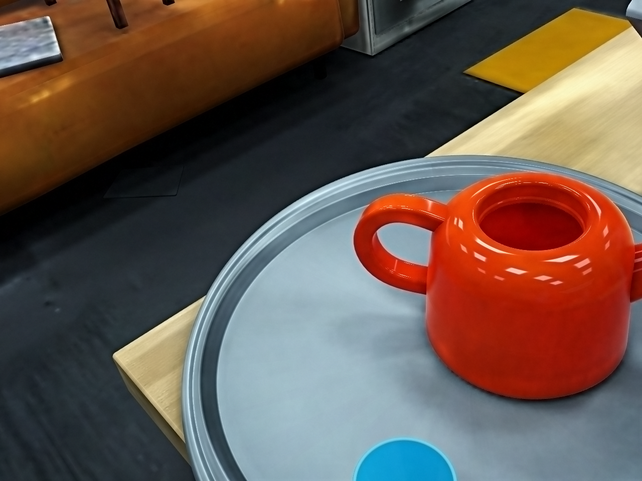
Can you measure the orange teapot at (500, 322) to pixel (441, 221) (feet)? Answer in a sentence. -> The straight-line distance between the orange teapot at (500, 322) and pixel (441, 221) is 0.2 ft.
Need depth of pixel (247, 350) from the camera. (Unit: feet) Answer in a sentence. -> Pixel (247, 350) lies at roughly 1.3 ft from the camera.
How far would I have to move to get from pixel (183, 268) to the grey rectangular slab at (24, 53) in a straight line (feet)? Answer in a sentence. -> The distance from pixel (183, 268) to the grey rectangular slab at (24, 53) is 2.0 ft.
What's the z-distance of pixel (441, 221) from the camera (feet)? Answer in a sentence. -> Pixel (441, 221) lies at roughly 1.2 ft from the camera.
